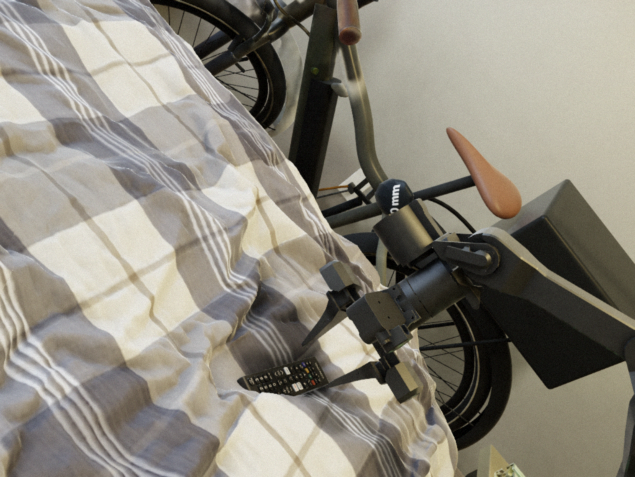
The estimated depth of the bike at [575, 255] from the camera is 1.32 m.
The camera sees the black remote at [286, 379] at a depth of 0.76 m.
For the spot at [284, 146] versus the spot at [301, 330], the deeper object is the spot at [284, 146].
Between the spot at [345, 359] and the spot at [213, 282], the one lying at greater depth is the spot at [345, 359].
The depth of the spot at [289, 145] is 2.17 m.
The distance between the lens and the spot at [581, 125] is 1.86 m.
In this image, the depth of the spot at [608, 195] is roughly 1.89 m.
A string stretched from the spot at [301, 330] to the black remote at [286, 379] would measure 0.10 m.
